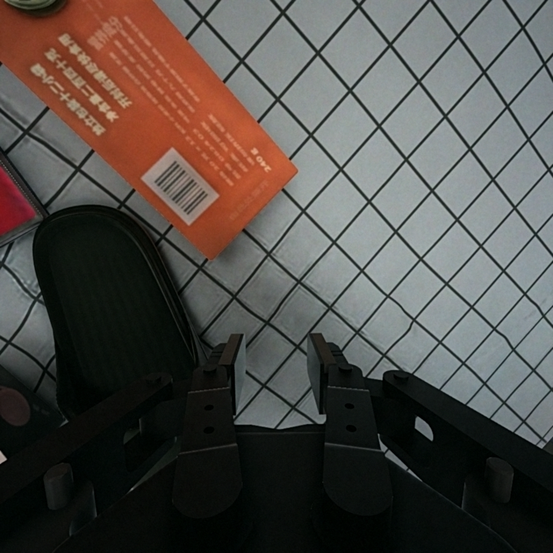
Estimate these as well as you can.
Report the depth difference of the spot at pixel (x=399, y=213) with respect to the orange box at (x=147, y=133).
a. 0.91 m
b. 0.20 m
c. 0.42 m
d. 0.09 m

d.

What's the distance to the spot at pixel (x=325, y=256) from the camera position?
a. 0.26 m
b. 0.48 m

a.

Tell me the distance from the viewpoint to the spot at pixel (x=115, y=122).
a. 0.17 m
b. 0.04 m
c. 0.09 m

a.

Which is nearest the camera out of the spot at pixel (x=363, y=260) and the spot at pixel (x=172, y=135)?
a. the spot at pixel (x=172, y=135)
b. the spot at pixel (x=363, y=260)

a.

